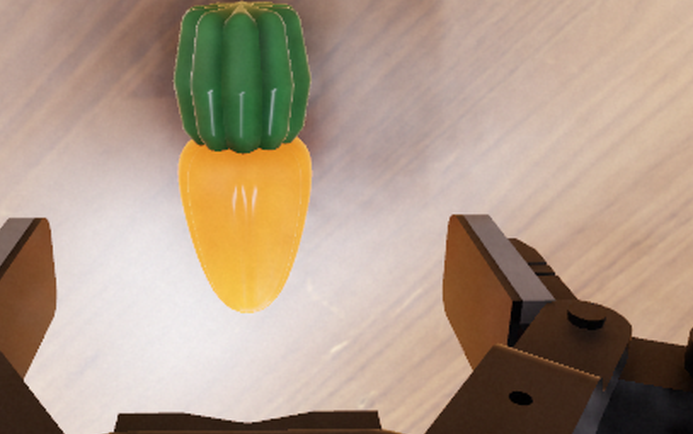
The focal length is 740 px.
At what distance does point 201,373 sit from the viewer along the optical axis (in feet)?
0.857

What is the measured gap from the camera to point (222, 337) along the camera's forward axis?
257 mm

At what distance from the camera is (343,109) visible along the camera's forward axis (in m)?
0.231

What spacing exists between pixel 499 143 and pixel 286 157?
0.251 ft

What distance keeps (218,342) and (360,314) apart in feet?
0.164

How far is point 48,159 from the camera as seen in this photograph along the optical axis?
22.6 centimetres

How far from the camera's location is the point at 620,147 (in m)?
0.247

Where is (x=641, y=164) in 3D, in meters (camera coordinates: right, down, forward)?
(0.094, -0.018, 0.250)

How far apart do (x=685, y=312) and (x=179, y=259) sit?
17.5 centimetres

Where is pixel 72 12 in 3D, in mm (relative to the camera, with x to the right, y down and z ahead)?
(-82, -61, 210)

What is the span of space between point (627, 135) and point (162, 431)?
202mm

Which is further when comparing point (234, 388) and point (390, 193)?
point (234, 388)

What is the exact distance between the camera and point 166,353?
0.257 m

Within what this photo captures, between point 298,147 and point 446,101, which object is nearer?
point 298,147

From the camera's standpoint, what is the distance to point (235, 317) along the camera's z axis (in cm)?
25.4

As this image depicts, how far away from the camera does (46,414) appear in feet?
0.248

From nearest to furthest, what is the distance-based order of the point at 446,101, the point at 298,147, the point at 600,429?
1. the point at 600,429
2. the point at 298,147
3. the point at 446,101
